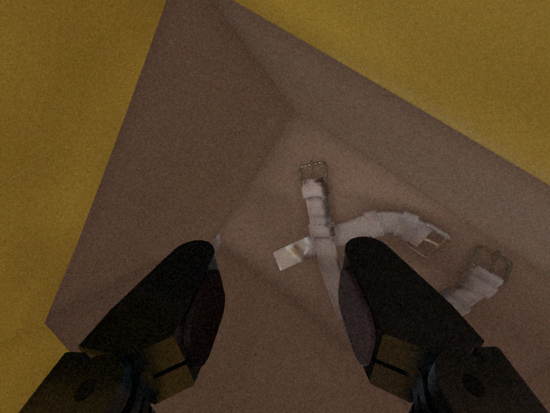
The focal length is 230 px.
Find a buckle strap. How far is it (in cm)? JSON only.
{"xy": [322, 228], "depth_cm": 21.0}
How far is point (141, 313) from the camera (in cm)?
8.3
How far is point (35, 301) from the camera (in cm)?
10.1
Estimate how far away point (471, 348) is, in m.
0.072
